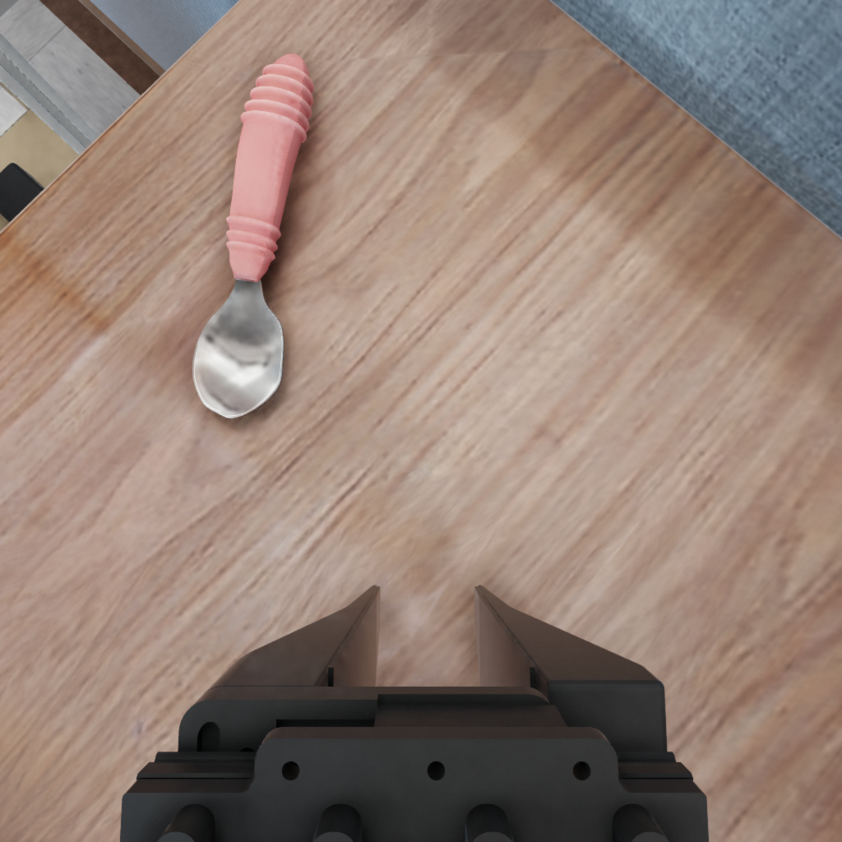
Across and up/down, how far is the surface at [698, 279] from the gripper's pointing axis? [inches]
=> In gripper coordinates, pointing the fingers straight at the surface at [698, 279] calls for a shift of 4.0 inches right and 4.5 inches up.
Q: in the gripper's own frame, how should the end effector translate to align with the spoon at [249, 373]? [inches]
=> Move the gripper 2.5 inches left and 3.1 inches up.
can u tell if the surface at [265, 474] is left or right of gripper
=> Pretty sure it's left.
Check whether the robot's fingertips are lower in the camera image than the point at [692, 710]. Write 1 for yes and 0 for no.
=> 0.
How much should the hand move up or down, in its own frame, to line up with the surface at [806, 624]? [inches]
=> The up/down move of the end effector in its own frame that lines it up with the surface at [806, 624] is 0.4 inches down.
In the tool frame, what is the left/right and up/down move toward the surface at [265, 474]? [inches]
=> Aligning the claw with the surface at [265, 474] in the gripper's own frame takes 2.3 inches left and 1.7 inches up.
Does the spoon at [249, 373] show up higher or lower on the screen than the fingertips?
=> In the frame, the spoon at [249, 373] appears higher than the fingertips.
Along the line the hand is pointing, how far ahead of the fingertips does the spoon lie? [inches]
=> The spoon is 0.4 inches ahead.
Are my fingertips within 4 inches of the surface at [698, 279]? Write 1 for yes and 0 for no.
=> 0
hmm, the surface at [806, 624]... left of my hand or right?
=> Right, I think.
